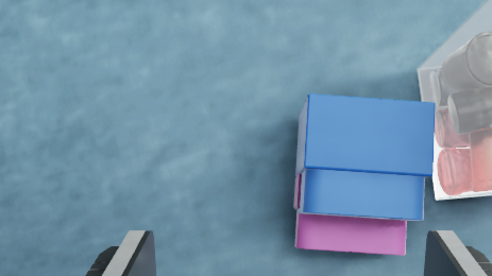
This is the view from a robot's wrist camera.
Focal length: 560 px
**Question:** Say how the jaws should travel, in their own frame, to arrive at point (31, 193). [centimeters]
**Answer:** 14.6 cm left; 3.2 cm down; 14.0 cm forward

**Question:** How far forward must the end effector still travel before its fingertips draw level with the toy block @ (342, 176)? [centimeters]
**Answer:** 9.0 cm

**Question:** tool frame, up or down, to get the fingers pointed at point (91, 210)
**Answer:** down

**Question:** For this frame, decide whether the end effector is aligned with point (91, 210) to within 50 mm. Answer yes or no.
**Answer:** no

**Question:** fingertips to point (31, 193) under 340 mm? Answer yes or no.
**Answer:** yes

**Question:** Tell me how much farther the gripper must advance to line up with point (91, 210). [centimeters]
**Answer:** 13.7 cm

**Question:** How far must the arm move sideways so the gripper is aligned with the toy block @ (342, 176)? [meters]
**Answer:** 0.028 m right

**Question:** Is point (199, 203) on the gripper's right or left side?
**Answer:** left

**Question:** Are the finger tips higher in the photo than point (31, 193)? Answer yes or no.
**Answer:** no

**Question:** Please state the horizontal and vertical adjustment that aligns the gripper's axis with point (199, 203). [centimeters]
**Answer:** 4.8 cm left; 3.8 cm down

